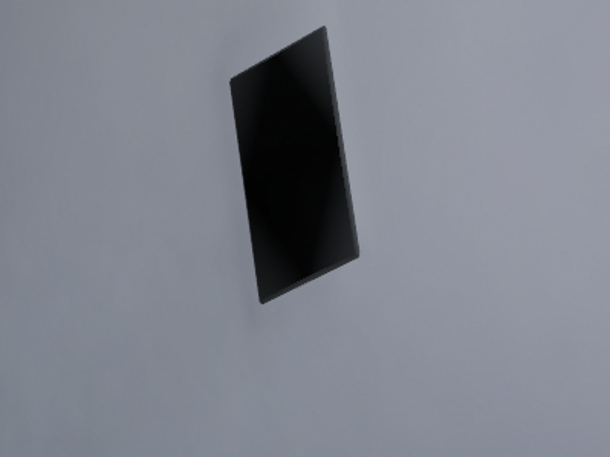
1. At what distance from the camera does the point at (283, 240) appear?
1.7m
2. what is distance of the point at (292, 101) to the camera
1.7m
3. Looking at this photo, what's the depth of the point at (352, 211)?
1.6m
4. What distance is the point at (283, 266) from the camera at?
1.7m
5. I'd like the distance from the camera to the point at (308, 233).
1.7m
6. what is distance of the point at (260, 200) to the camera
1.7m
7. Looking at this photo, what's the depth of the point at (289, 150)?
1.7m
